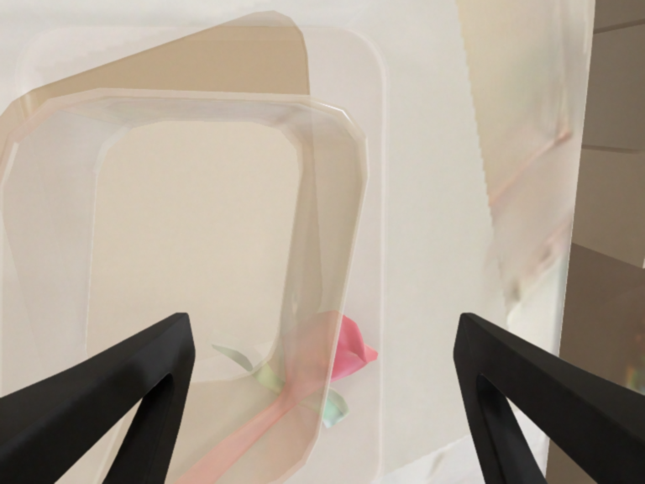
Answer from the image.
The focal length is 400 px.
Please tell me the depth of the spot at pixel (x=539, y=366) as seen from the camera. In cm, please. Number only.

6.4

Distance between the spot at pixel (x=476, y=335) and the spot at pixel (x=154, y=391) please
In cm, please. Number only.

7.1

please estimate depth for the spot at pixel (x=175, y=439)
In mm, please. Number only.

89

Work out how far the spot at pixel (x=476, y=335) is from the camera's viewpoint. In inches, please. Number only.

3.4

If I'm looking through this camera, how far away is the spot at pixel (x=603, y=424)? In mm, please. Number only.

50

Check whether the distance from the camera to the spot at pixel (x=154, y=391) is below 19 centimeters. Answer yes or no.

yes

